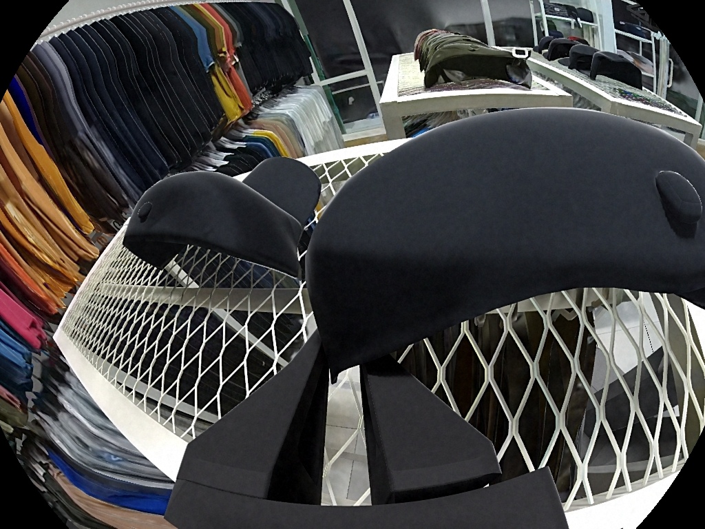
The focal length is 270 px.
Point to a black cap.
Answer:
(178, 208)

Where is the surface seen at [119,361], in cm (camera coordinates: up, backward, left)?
(-27.0, -50.4, 64.5)

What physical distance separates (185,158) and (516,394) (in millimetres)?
1158

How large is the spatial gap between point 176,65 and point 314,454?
1231 mm

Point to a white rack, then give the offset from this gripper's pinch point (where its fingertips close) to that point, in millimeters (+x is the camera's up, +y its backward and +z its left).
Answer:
[551, 299], offset (8, -18, -122)

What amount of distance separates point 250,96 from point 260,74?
0.203m

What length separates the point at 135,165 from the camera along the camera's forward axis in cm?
61.4

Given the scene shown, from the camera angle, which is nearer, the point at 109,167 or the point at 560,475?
the point at 560,475

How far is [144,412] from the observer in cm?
14.8

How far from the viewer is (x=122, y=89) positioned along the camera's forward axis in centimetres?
48.8

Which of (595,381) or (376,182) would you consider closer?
(376,182)

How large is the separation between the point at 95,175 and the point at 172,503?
889 millimetres

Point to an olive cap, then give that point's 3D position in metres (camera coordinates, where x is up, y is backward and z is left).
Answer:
(516, 73), at (0.368, -0.352, -0.316)

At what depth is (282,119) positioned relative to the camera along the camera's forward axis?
4.500 feet

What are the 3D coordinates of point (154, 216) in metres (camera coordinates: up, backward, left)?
(0.038, -0.168, 0.156)

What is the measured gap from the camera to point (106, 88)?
439 mm

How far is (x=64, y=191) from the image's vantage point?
1.298 ft

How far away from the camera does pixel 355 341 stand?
60 millimetres

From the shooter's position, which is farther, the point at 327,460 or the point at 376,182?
the point at 327,460

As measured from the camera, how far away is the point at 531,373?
0.106 m
